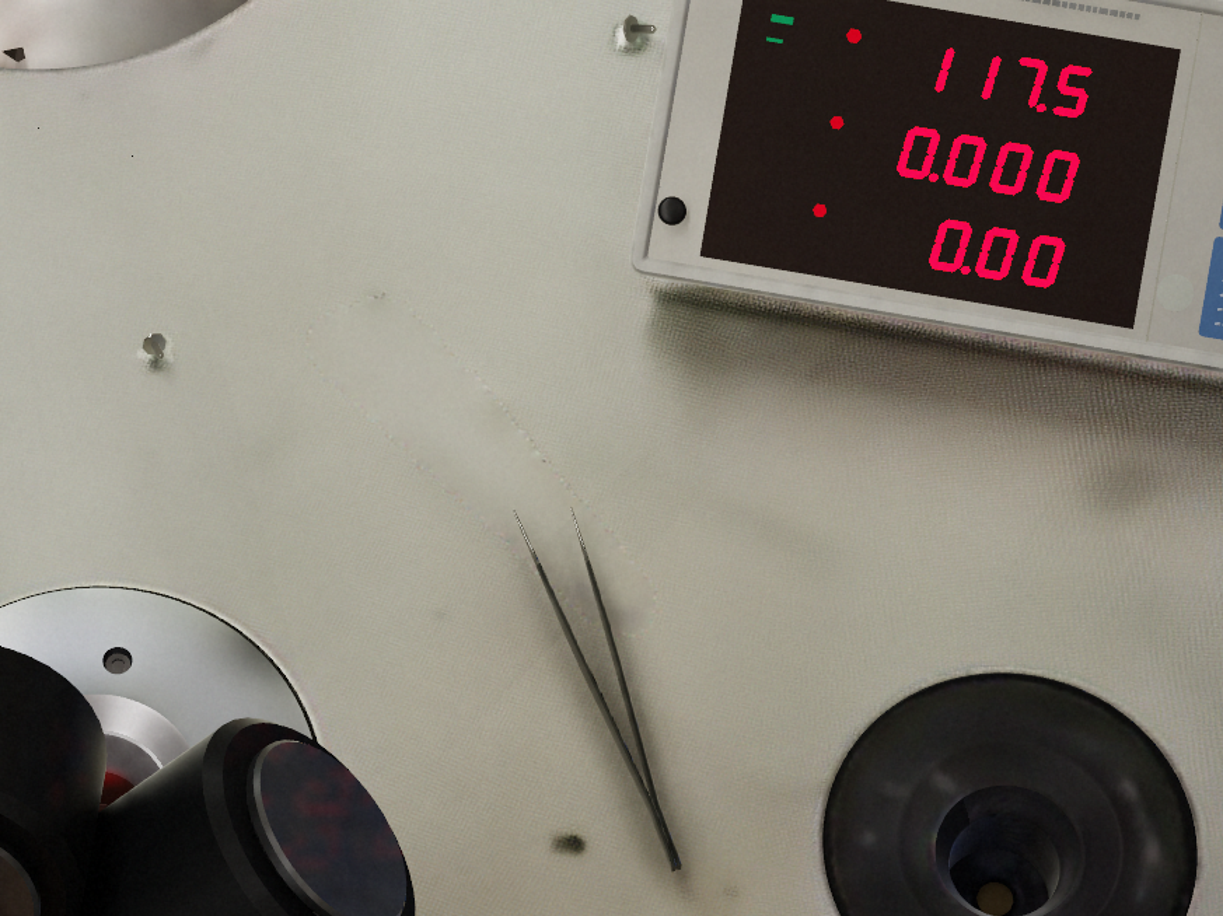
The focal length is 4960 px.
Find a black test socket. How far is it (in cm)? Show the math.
Location: (1044, 902)
Edges: (822, 848), (1197, 848)
Apparent size = 1197 − 822 = 375 px
Physical size ≈ 10.0 cm
Distance from the camera = focal length × physical size ÷ apparent size = 4960 × 10.0 ÷ 375 = 132.3 cm
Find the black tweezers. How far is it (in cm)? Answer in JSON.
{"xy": [660, 822], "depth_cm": 130.4}
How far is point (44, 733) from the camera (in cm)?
103.1
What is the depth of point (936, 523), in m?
1.354
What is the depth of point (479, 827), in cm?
130.9
